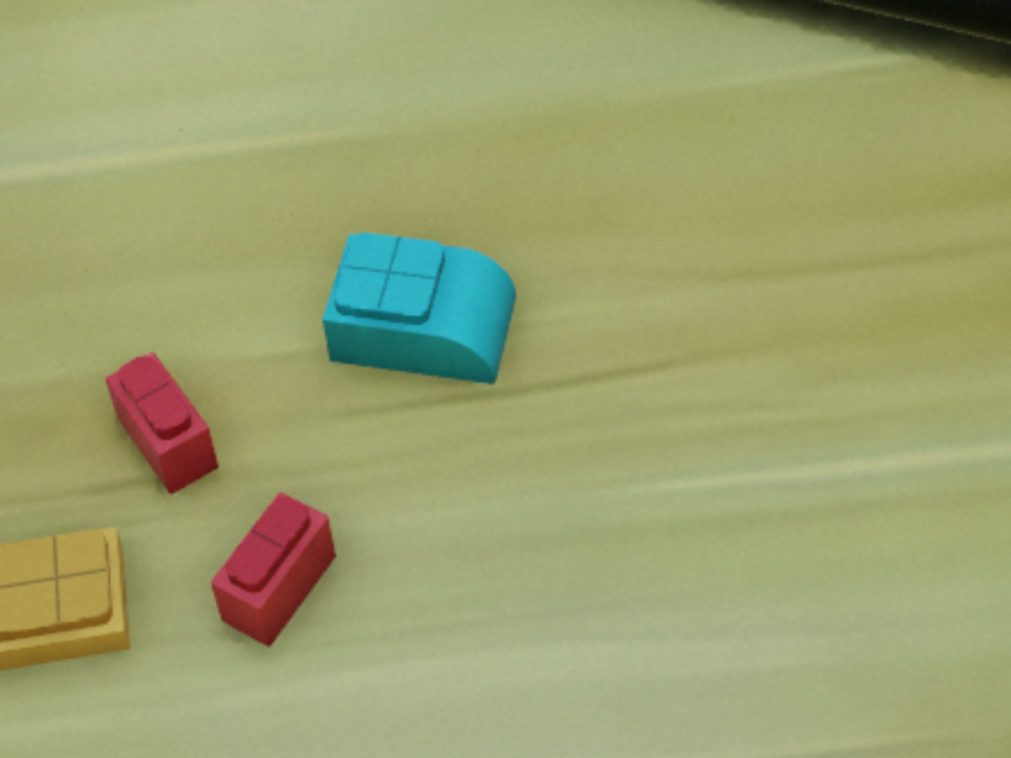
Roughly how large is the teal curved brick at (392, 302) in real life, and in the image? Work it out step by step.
Actual size ~ 5.2 cm
Edges: (329, 293), (511, 319)
Size in pixels = sqrt((511 - 329)**2 + (319 - 293)**2) = 184 px
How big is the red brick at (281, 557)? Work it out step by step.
Actual size ~ 3.7 cm
Edges: (231, 626), (317, 509)
Size in pixels = sqrt((317 - 231)**2 + (626 - 509)**2) = 145 px
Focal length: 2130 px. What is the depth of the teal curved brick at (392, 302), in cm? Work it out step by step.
Distance from the camera = focal length * actual size / size in pixels = 2130 * 5.2 / 184 = 60.2 cm
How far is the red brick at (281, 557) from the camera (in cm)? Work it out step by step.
Distance from the camera = focal length * actual size / size in pixels = 2130 * 3.7 / 145 = 54.4 cm
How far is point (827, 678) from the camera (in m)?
0.517
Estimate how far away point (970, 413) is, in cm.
56.1
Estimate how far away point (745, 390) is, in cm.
57.5
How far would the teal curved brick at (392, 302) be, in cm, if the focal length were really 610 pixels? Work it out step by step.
Distance from the camera = focal length * actual size / size in pixels = 610 * 5.2 / 184 = 17.2 cm
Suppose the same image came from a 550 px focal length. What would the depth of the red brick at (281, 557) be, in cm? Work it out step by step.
Distance from the camera = focal length * actual size / size in pixels = 550 * 3.7 / 145 = 14.0 cm
